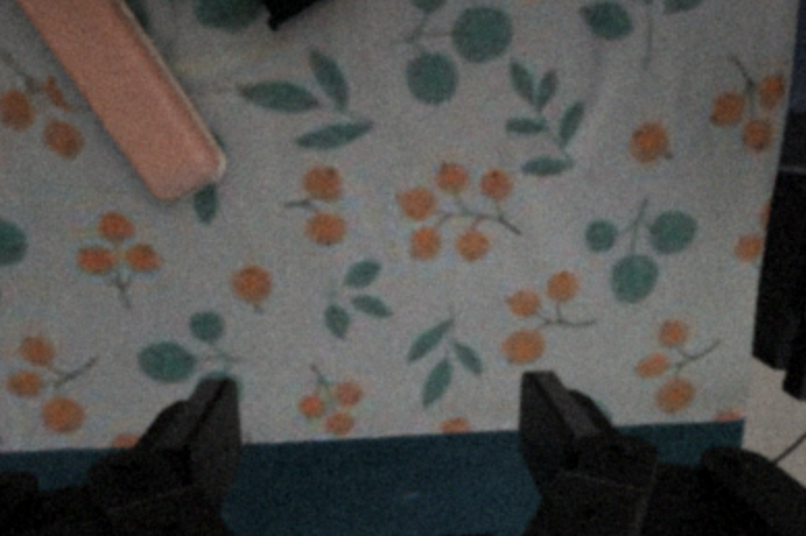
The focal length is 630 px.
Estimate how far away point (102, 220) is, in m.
0.396
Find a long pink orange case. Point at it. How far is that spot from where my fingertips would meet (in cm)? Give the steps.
Where the fingertips would meet: pixel (381, 411), depth: about 15.5 cm
Long pink orange case: pixel (75, 32), depth: about 34.3 cm
Ahead = object depth - fingertip depth = 34.3 - 15.5 = 18.8 cm
Right of the fingertips: about -18.1 cm
Down from the fingertips: about -18.4 cm
Distance = sqrt(ahead^2 + right^2 + down^2) = sqrt(18.8^2 + (-18.1)^2 + (-18.4)^2) = 31.9 cm
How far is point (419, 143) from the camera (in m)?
0.396
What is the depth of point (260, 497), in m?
0.470
